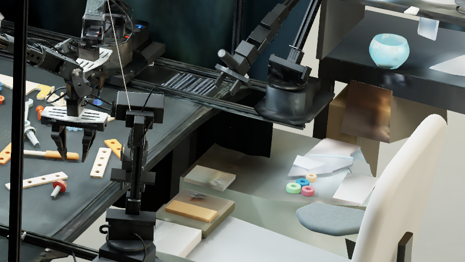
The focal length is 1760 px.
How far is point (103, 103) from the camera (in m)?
4.545
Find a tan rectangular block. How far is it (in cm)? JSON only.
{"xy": [185, 209], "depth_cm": 442.0}
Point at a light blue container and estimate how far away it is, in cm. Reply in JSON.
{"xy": [380, 47], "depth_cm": 482.8}
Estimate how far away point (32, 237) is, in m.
3.842
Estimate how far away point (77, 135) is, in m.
4.362
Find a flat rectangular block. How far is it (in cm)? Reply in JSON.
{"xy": [215, 203], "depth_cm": 448.6}
